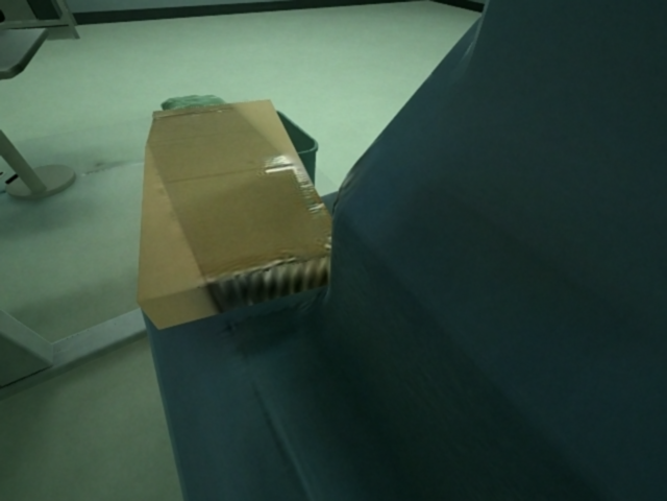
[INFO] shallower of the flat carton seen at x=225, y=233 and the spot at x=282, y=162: The flat carton seen at x=225, y=233
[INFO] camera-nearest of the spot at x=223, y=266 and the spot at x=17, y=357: The spot at x=223, y=266
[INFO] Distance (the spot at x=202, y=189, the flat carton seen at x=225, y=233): 8.7 cm
